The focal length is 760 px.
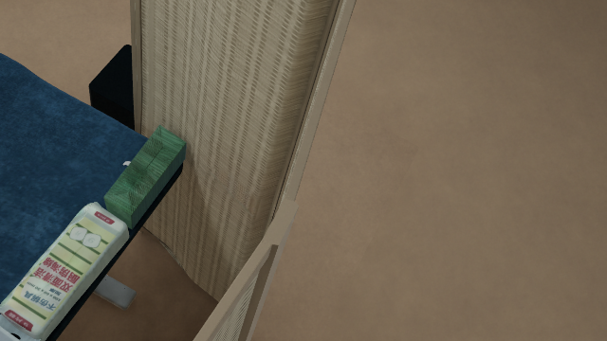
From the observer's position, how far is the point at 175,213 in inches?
90.60

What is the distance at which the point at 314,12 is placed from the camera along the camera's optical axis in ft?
4.07

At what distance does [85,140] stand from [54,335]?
0.50 meters

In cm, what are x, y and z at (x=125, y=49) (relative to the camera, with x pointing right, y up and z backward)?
(-62.9, 42.7, -270.3)

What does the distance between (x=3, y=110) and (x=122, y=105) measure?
68.1 centimetres

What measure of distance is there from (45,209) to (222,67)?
0.62 m

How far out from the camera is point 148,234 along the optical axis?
8.507ft

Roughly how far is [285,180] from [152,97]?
17.51 inches

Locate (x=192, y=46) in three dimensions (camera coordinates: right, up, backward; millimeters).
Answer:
(-231, 257, -1589)

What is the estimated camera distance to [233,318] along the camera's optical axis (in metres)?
0.89

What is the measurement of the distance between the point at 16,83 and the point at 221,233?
2.166 ft

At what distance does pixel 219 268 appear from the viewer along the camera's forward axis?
7.507 ft

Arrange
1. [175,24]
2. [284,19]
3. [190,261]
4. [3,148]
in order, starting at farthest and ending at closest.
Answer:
[190,261] > [3,148] > [175,24] > [284,19]

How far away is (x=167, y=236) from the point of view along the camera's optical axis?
250.0 cm

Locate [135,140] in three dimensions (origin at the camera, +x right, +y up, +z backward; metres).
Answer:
(-0.428, 0.076, -1.945)

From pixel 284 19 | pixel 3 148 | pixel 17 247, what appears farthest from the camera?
pixel 3 148

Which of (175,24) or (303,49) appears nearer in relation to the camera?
(303,49)

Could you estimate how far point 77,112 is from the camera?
6.422ft

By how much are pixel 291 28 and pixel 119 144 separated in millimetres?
804

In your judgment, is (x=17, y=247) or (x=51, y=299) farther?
(x=17, y=247)

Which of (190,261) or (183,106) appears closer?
(183,106)

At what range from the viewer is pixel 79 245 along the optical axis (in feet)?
5.59

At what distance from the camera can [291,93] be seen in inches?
56.30
